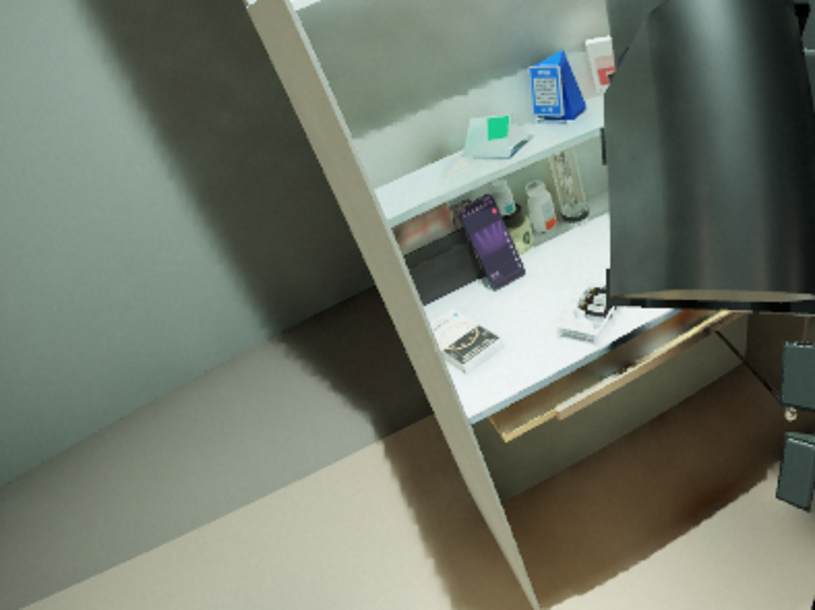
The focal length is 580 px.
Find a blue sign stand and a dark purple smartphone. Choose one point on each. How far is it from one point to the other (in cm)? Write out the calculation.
Blue sign stand: at (549, 79), depth ≈ 93.0 cm
Dark purple smartphone: at (489, 242), depth ≈ 98.1 cm
Difference in the image plane ≈ 32.6 cm
Depth difference = 98.1 - 93.0 = 5.1 cm
Distance = sqrt(difference in the image plane^2 + depth difference^2) = sqrt(32.6^2 + 5.1^2) = 33.0 cm
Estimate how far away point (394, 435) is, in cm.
202.2
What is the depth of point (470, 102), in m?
0.982
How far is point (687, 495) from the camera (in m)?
1.425
